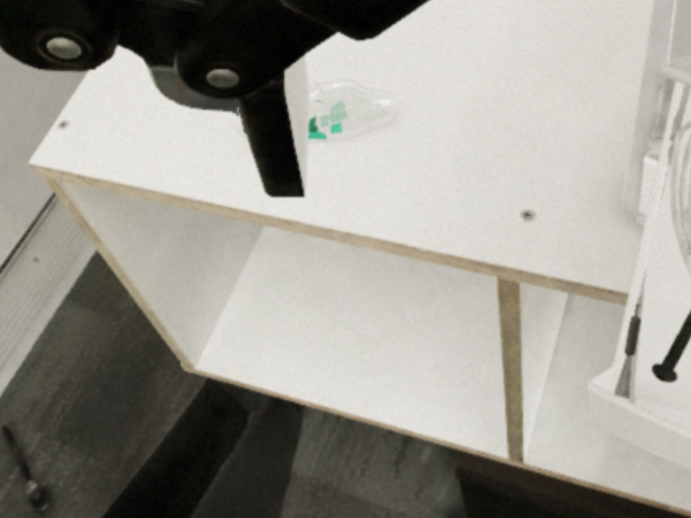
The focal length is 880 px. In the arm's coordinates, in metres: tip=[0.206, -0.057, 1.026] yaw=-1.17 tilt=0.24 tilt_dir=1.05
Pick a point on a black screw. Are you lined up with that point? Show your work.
Black screw: at (675, 355)
Spot straight below the gripper: below the image
Offset right in the image ≈ 0.059 m
Offset up in the image ≈ 0.048 m
Image right, in the arm's axes = (cos(yaw), sin(yaw)) = (cos(-1.17), sin(-1.17)) = (0.390, -0.921)
Image up, in the arm's axes = (-sin(yaw), cos(yaw)) = (0.921, 0.390)
Move = offset right · image right + offset up · image up = 0.059 · (0.390, -0.921) + 0.048 · (0.921, 0.390) = (0.067, -0.036) m
Target = tip + move = (0.206, -0.057) + (0.067, -0.036) = (0.273, -0.093) m
Distance to move = √(0.067² + (-0.036)²) = 0.076 m
Lined up (within 0.02 m)? 0.076 ≥ 0.02, so no
